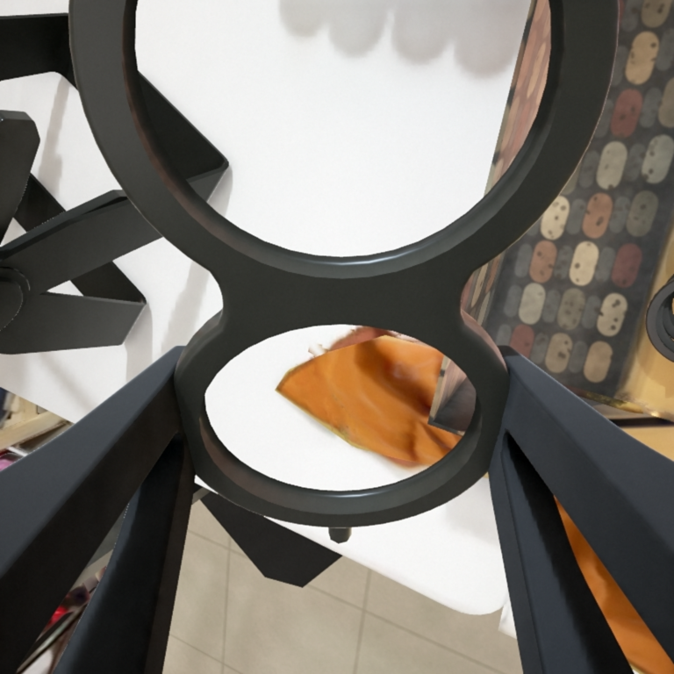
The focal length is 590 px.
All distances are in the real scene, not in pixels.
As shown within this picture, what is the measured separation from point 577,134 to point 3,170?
12.90 inches

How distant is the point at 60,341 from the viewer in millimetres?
469

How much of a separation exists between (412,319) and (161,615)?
0.056 m

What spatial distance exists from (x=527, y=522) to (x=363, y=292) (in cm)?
4.3

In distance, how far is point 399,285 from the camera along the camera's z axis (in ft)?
0.250

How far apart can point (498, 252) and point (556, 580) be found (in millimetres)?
48

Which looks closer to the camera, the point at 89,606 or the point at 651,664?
the point at 89,606

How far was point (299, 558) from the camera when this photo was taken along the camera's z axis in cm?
112.7

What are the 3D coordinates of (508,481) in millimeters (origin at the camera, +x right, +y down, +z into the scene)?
(26, 22, 91)

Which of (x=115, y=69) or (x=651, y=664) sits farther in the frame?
(x=651, y=664)

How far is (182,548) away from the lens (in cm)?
9.5

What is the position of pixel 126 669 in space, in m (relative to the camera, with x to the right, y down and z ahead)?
(-0.028, 0.044, 0.079)

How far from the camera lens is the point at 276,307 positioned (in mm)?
78

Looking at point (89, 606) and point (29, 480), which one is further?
point (89, 606)

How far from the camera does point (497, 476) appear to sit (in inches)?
3.76

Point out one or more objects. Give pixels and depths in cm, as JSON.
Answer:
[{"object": "ring strip", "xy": [402, 276], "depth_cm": 7.5}]

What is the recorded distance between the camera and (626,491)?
0.057m

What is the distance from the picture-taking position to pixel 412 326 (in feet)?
0.265
